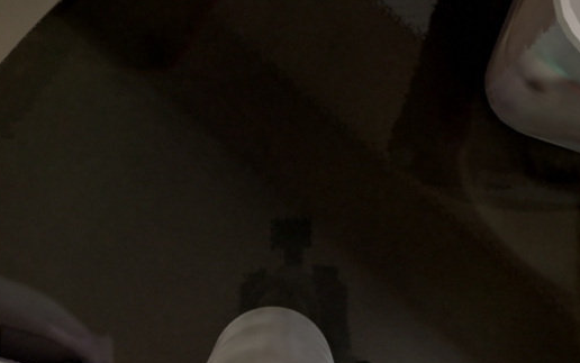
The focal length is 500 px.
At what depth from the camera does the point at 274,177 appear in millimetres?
255

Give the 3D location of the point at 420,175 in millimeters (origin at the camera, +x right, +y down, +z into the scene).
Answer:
(67, -3, 254)

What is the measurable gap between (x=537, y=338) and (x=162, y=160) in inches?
8.19

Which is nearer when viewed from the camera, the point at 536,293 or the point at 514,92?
the point at 514,92

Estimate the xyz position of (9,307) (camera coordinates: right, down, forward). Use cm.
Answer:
(-14.0, 6.3, 25.1)

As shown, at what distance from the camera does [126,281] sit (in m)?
0.25

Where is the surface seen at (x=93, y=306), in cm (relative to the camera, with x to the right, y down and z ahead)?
(-9.8, 6.2, 25.0)

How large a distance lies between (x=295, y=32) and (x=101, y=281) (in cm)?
16.1

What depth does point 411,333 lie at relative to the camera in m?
0.25

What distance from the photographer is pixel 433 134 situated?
0.26 m

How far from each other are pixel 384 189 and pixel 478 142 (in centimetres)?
5.4

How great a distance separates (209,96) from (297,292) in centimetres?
11.0

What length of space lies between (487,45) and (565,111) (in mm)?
97

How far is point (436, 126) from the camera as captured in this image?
0.840 feet

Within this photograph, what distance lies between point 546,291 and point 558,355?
32mm

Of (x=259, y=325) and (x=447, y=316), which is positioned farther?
(x=447, y=316)

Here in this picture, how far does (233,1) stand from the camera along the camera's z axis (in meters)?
0.26

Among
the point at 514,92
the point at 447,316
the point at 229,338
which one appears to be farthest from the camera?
the point at 447,316

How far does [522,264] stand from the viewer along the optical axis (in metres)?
0.25

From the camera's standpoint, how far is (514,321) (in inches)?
9.69

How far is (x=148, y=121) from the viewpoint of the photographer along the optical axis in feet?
0.85

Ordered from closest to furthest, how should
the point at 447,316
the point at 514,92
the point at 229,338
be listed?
the point at 229,338 → the point at 514,92 → the point at 447,316
